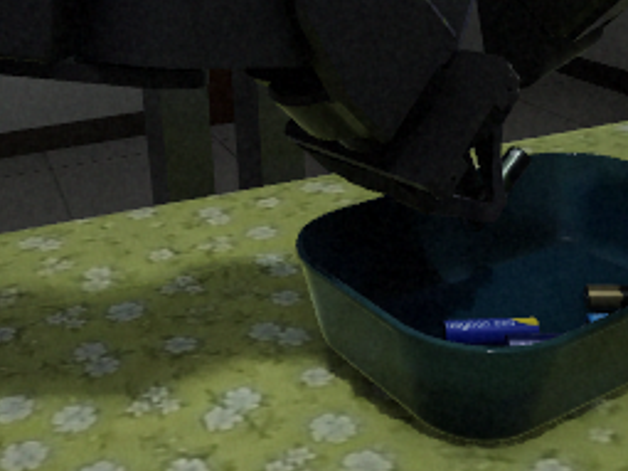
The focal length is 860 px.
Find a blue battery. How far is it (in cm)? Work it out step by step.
Location: (456, 331)
Opposite edges: (441, 331), (539, 331)
Span in the image = 539 - 441 = 98 px
Real span ≈ 5.1 cm
Depth = focal length * real span / span in the image = 860 * 5.1 / 98 = 44.8 cm
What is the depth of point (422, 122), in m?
0.367
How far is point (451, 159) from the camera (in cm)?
34.8
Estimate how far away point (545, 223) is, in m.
0.567
